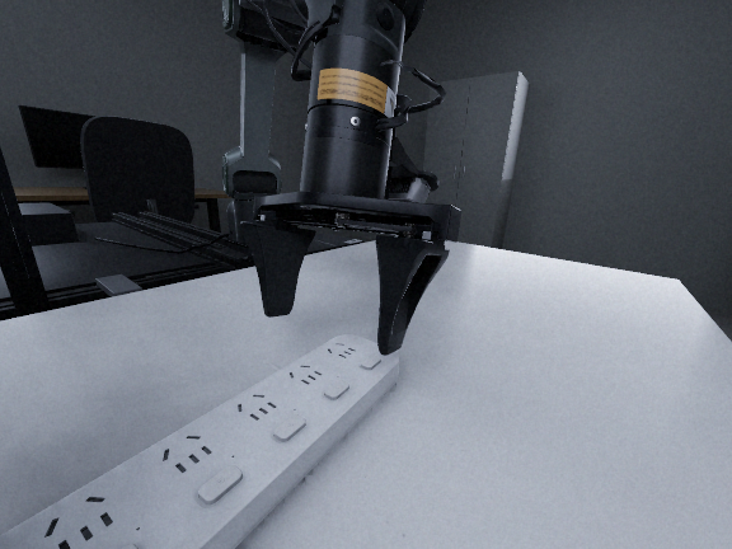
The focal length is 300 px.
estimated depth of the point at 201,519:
139mm
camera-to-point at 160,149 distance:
1619mm
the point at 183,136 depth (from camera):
1685mm
